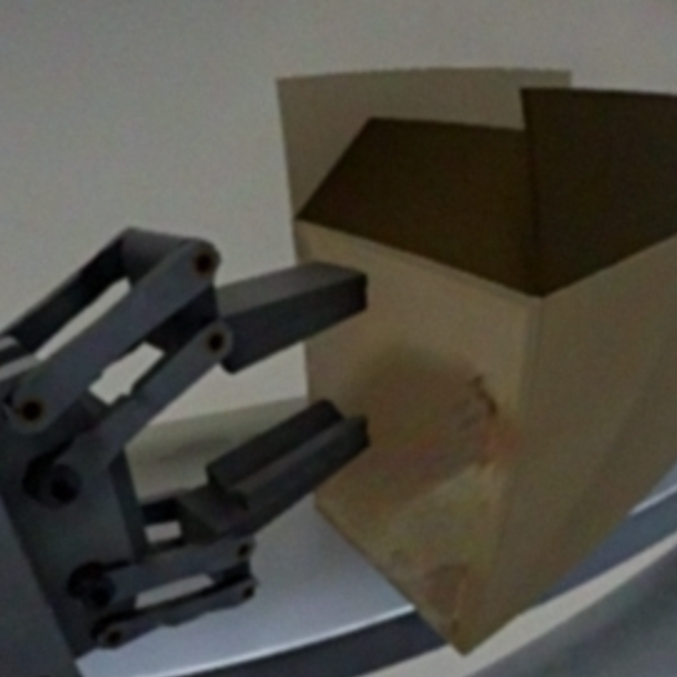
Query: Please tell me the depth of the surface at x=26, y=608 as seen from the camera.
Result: About 10.2cm
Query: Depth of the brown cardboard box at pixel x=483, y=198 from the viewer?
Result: About 15.2cm
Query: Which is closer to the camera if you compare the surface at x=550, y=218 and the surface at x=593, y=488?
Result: The surface at x=550, y=218
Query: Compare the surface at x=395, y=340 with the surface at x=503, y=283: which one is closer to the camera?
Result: The surface at x=503, y=283
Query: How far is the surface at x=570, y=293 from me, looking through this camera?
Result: About 13.4cm
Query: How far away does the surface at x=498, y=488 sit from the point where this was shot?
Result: About 15.4cm
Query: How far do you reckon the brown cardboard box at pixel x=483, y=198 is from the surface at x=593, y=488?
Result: About 11.3cm
